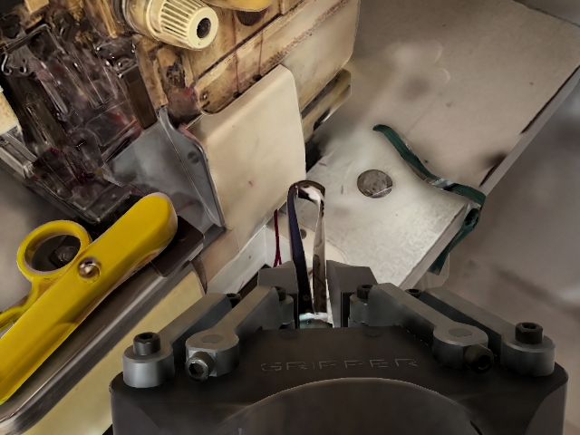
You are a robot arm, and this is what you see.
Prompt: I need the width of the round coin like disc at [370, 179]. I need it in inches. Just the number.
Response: 0.9

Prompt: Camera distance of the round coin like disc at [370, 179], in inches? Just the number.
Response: 14.4

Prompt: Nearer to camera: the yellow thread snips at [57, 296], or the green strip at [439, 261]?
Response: yellow thread snips

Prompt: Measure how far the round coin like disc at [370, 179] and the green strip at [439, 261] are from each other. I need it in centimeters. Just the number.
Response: 10.3

